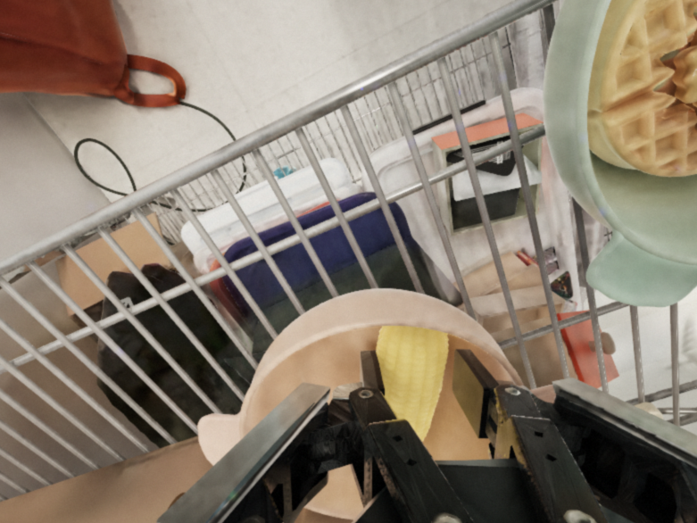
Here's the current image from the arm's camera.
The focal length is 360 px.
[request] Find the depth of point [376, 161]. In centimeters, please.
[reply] The depth is 55.6 cm.
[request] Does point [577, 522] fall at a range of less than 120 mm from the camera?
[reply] Yes
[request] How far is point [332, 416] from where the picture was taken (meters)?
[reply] Its depth is about 0.115 m.
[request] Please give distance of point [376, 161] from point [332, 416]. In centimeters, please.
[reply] roughly 48.5 cm
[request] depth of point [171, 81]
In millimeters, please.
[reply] About 791 mm from the camera.
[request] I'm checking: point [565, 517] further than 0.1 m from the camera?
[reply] No
